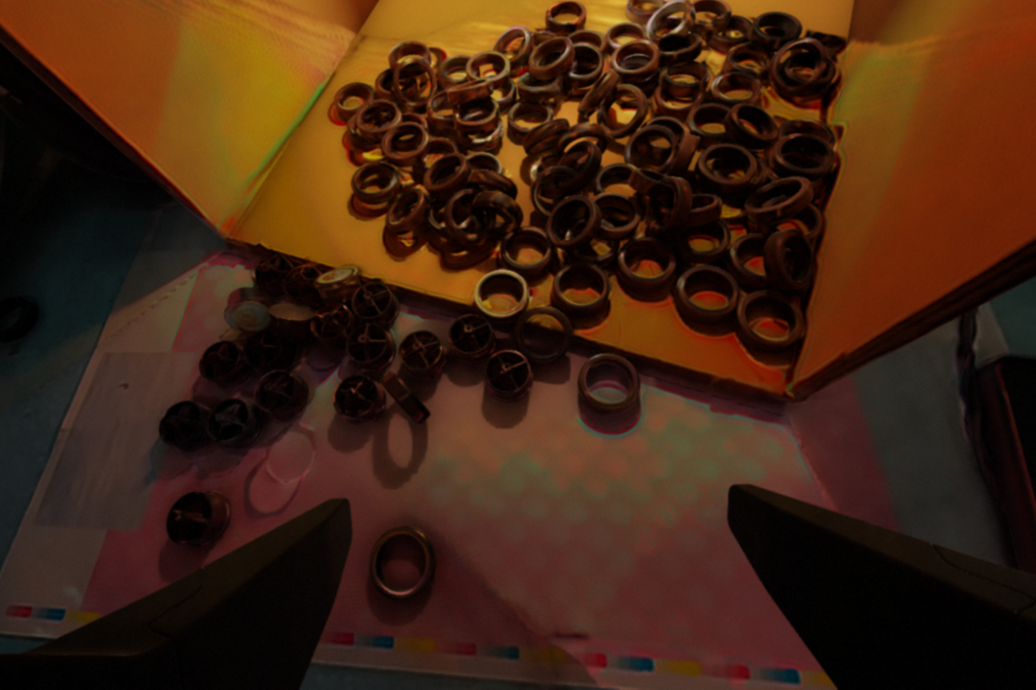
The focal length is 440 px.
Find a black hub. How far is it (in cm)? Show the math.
Pixel: (185, 435)
Edges: (184, 450), (187, 400)
Apparent size = √((187 - 184)² + (450 - 400)²) = 50 px
Physical size ≈ 2.9 cm
Distance = focal length · physical size / apparent size = 440 · 2.9 / 50 = 25.5 cm
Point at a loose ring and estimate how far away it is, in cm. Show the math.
Pixel: (430, 569)
Edges: (369, 563), (436, 563)
Apparent size = 436 - 369 = 67 px
Physical size ≈ 3.3 cm
Distance = focal length · physical size / apparent size = 440 · 3.3 / 67 = 21.7 cm
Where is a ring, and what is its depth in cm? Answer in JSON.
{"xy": [465, 127], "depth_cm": 30.7}
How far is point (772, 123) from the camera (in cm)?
28.2
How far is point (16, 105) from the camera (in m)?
0.28
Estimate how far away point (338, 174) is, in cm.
32.9
